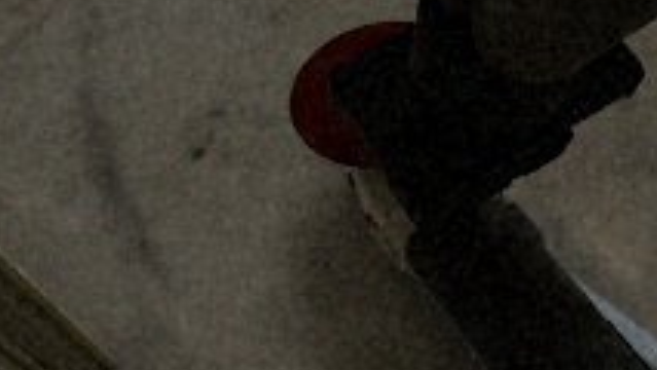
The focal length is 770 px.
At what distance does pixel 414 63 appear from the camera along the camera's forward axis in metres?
0.27

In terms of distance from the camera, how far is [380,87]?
0.948 ft

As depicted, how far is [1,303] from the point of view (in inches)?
14.17

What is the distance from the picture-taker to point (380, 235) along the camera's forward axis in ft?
1.38

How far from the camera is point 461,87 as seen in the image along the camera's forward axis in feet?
0.82

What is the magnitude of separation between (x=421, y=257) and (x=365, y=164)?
56 mm

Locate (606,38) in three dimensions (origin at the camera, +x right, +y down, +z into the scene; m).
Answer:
(0.076, -0.040, 0.217)

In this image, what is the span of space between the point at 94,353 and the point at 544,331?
23.9 centimetres

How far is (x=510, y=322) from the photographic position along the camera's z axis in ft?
1.14

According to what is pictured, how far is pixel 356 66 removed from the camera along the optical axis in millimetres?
293

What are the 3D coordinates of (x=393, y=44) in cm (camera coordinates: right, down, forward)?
(2.5, -5.3, 29.9)

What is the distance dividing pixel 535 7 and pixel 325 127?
189mm

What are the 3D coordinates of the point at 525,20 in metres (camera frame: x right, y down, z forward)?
(0.055, -0.045, 0.220)

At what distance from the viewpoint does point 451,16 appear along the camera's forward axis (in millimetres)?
247

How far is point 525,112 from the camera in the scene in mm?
259
